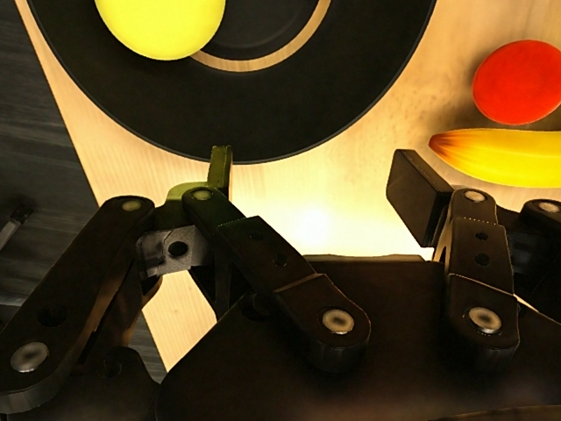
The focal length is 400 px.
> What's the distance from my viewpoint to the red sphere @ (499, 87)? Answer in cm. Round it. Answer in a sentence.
I'd say 22 cm.
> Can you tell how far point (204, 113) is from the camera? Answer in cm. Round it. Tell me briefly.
22 cm from the camera.
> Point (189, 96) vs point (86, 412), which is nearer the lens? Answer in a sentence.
Pretty sure it's point (86, 412).
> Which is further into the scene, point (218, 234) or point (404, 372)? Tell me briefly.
point (218, 234)
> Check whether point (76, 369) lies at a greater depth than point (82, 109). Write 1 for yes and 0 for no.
0
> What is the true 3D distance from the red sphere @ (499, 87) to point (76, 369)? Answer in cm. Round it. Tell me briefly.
Estimated: 23 cm.
